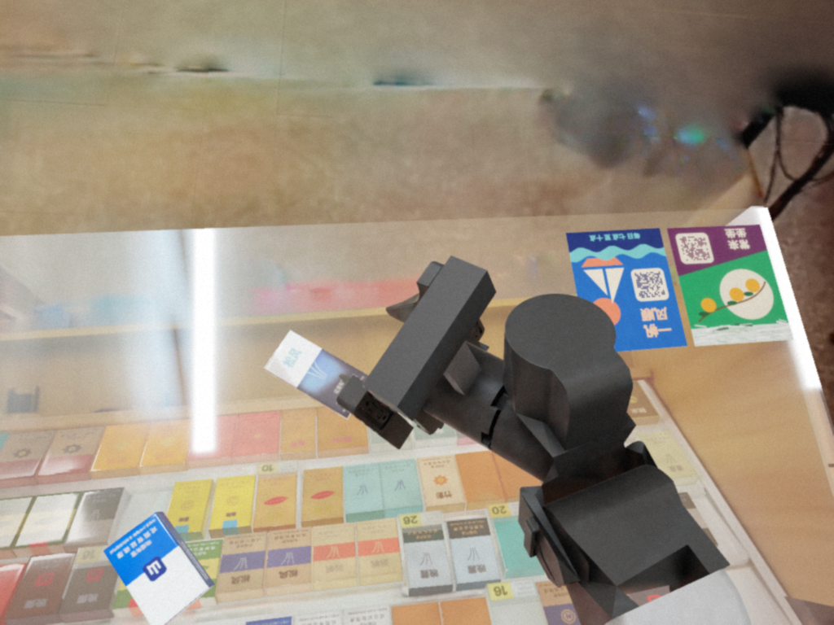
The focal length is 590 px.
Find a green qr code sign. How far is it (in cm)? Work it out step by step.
Location: (711, 275)
Opposite edges: (716, 226), (744, 343)
Size in the image = √((744 - 716)² + (343 - 226)²) = 120 px
Physical size ≈ 14.6 cm
Depth = focal length × physical size / size in the image = 590 × 14.6 / 120 = 71.8 cm
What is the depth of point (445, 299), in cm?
32.6
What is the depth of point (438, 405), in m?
0.385
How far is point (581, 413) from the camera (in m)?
0.287
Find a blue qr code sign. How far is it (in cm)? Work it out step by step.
Location: (627, 283)
Opposite edges: (610, 230), (639, 349)
Size in the image = √((639 - 610)² + (349 - 230)²) = 122 px
Physical size ≈ 14.5 cm
Depth = focal length × physical size / size in the image = 590 × 14.5 / 122 = 70.1 cm
